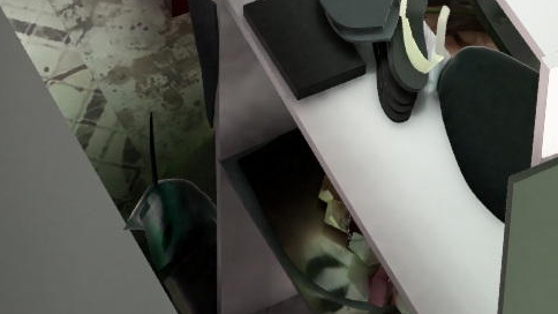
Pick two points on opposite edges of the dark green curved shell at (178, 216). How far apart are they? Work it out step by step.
True size ≈ 12.4 cm
Opposite edges: (147, 242), (206, 194)
Size in the image = √((206 - 147)² + (242 - 194)²) = 76 px
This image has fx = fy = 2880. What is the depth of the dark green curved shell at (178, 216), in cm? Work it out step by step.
Depth = focal length × true size / size in the image = 2880 × 12.4 / 76 = 469.9 cm
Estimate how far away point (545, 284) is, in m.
3.061
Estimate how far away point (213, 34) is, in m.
3.843
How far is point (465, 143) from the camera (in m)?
3.625
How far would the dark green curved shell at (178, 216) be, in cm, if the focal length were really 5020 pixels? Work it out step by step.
Depth = focal length × true size / size in the image = 5020 × 12.4 / 76 = 819.1 cm
